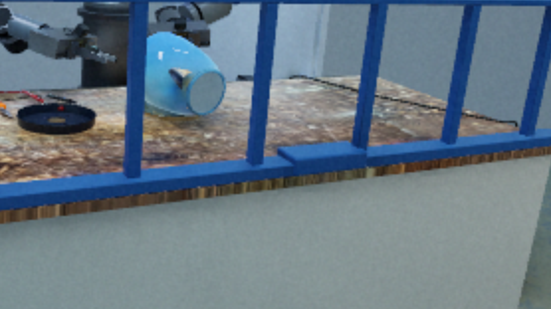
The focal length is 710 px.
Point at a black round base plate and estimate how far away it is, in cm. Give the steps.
Location: (24, 115)
Endpoints: (16, 118), (95, 118)
Apparent size = 95 - 16 = 79 px
Real size ~ 16.3 cm
Depth = focal length * real size / apparent size = 710 * 16.3 / 79 = 146.5 cm
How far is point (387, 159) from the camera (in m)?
1.291
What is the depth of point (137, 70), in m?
1.037
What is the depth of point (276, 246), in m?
1.251
